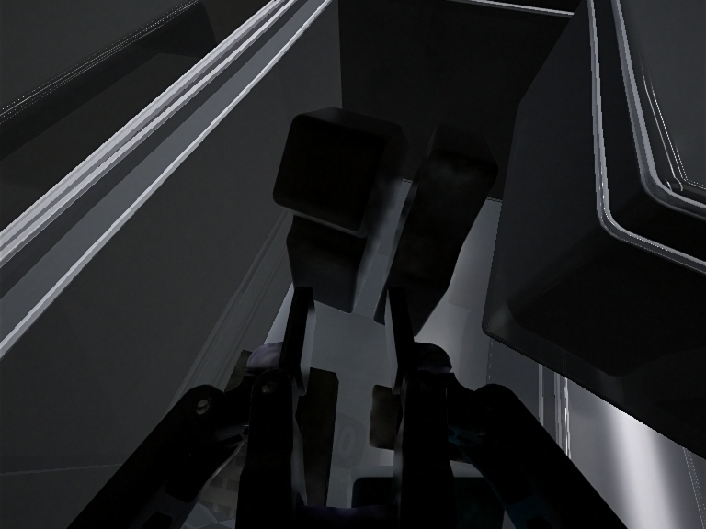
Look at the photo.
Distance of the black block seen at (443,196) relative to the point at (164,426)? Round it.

Roughly 5 inches.

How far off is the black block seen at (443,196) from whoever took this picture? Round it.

Roughly 5 inches.

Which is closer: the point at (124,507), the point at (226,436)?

The point at (124,507).

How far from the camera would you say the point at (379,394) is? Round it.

Roughly 4 inches.

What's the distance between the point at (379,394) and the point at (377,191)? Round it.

Roughly 3 inches.

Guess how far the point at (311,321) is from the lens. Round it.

Roughly 5 inches.

